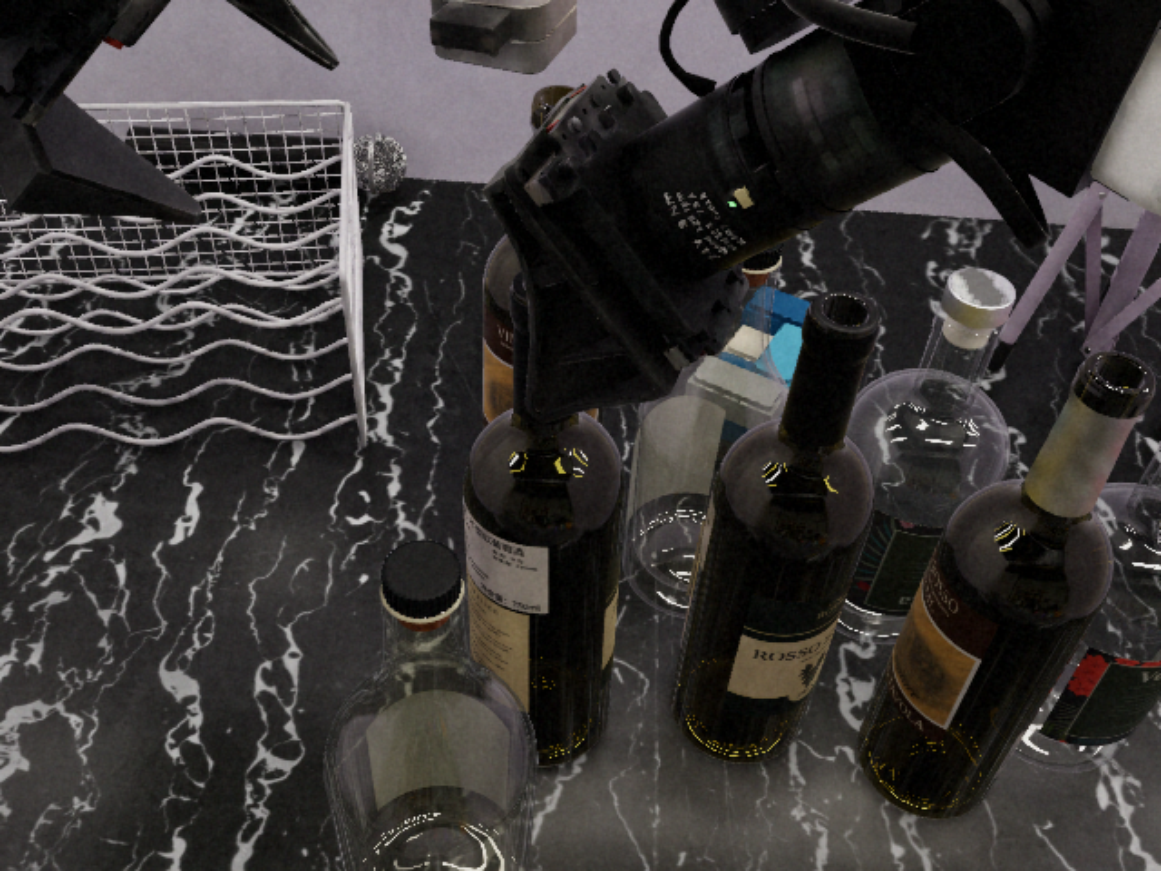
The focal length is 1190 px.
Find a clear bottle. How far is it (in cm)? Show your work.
Location: (398, 750)
Edge pixels: (330, 726), (532, 726)
Apparent span = 532 - 330 = 202 px
Actual span ≈ 8.4 cm
Distance from the camera = focal length × actual span / apparent span = 1190 × 8.4 / 202 = 49.5 cm
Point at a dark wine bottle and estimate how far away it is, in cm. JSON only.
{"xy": [967, 641], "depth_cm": 53.5}
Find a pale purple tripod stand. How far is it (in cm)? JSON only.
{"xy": [1105, 311], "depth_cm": 87.7}
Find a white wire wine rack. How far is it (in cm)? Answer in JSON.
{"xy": [356, 376], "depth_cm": 76.0}
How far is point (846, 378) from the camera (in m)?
0.48
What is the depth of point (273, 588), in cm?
72.2
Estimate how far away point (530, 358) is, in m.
0.47
